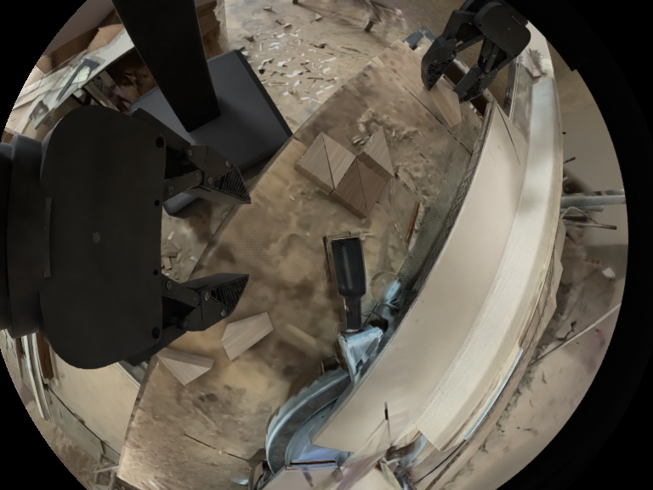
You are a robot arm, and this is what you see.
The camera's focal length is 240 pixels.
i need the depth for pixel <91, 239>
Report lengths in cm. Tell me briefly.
About 4.0 cm from the camera.
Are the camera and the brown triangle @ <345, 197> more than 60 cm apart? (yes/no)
No
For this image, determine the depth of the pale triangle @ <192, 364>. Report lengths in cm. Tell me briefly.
Depth: 21.7 cm.
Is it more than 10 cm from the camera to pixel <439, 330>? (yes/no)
Yes
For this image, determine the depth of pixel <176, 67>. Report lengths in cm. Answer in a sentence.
That's 38.4 cm.
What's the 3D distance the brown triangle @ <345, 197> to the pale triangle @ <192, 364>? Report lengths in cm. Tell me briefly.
roughly 26.2 cm
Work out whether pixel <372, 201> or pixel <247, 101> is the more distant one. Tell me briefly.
Pixel <247, 101>, by depth.
